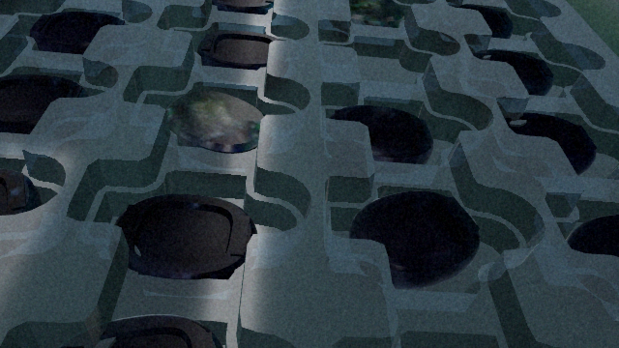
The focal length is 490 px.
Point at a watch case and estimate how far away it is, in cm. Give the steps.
Pixel: (431, 241)
Edges: (382, 197), (455, 276)
Apparent size = sqrt((455 - 382)^2 + (276 - 197)^2) = 108 px
Real size: about 2.5 cm
Depth = focal length * real size / apparent size = 490 * 2.5 / 108 = 11.3 cm
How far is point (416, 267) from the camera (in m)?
0.106
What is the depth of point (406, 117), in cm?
14.7
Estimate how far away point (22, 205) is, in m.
0.106
